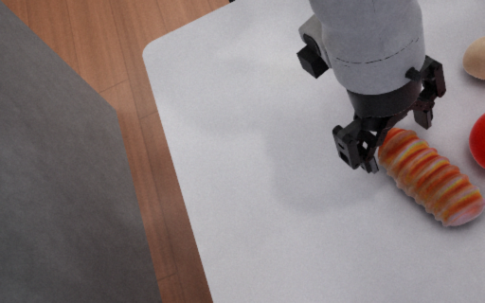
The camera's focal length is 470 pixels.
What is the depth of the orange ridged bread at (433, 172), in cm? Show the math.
Physical span ≈ 6.2 cm
Opposite edges: (413, 197), (446, 158)
Span in pixels = √((446 - 413)² + (197 - 158)²) = 51 px
Distance = focal length · physical span / span in pixels = 470 · 6.2 / 51 = 57.1 cm
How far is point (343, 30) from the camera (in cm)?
38.2
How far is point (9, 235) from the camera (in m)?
0.875
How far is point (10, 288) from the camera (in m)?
0.815
